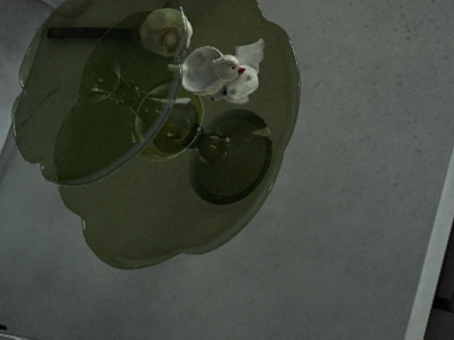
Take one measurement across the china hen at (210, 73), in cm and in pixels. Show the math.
Real size ≈ 4.5 cm
Opposite edges: (200, 94), (221, 53)
Size in pixels = sqrt((221 - 200)^2 + (94 - 53)^2) = 46 px
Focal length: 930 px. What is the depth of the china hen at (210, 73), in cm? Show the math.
Distance from the camera = focal length * real size / size in pixels = 930 * 4.5 / 46 = 91.0 cm
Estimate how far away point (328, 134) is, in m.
0.978
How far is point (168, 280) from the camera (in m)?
1.040
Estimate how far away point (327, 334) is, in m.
0.902
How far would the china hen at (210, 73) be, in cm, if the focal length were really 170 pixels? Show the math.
Distance from the camera = focal length * real size / size in pixels = 170 * 4.5 / 46 = 16.6 cm
